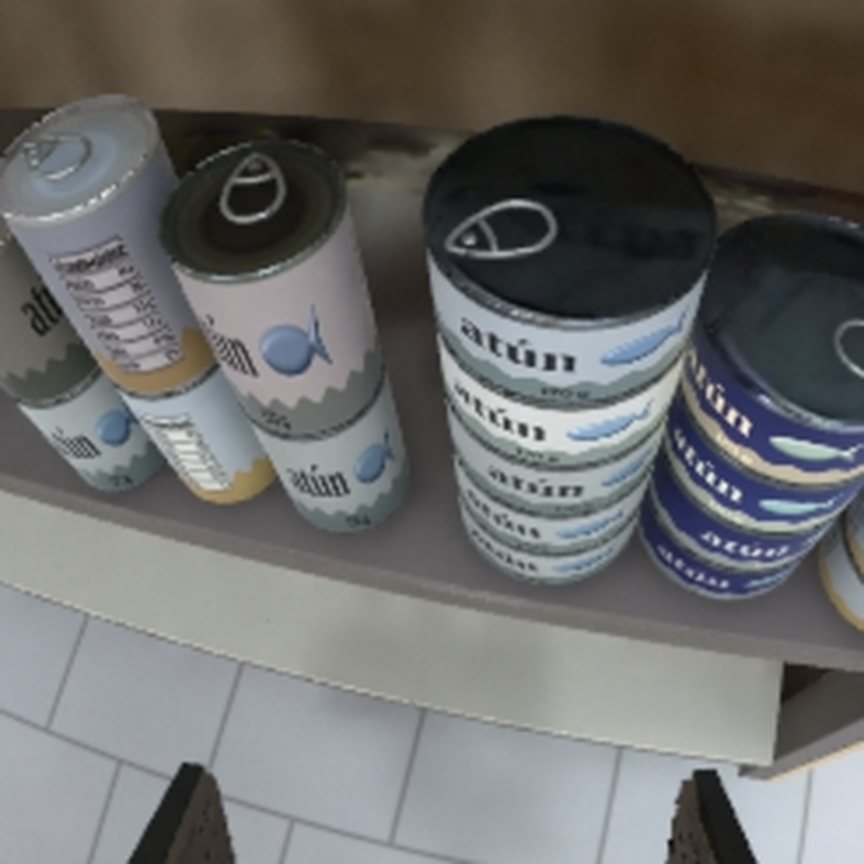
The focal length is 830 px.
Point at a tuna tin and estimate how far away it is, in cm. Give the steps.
Position in the image: (554, 204)
Endpoints: (426, 258), (710, 258)
Apparent size = 710 - 426 = 284 px
True size ≈ 7.6 cm
Distance from the camera = focal length * true size / apparent size = 830 * 7.6 / 284 = 22.2 cm
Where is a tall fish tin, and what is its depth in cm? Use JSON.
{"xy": [267, 257], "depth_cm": 23.4}
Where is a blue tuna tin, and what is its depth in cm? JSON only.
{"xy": [830, 295], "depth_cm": 25.3}
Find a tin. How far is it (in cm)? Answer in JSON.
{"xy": [117, 176], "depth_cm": 23.4}
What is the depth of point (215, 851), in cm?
12.3
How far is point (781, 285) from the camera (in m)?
0.256
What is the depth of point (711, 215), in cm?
22.2
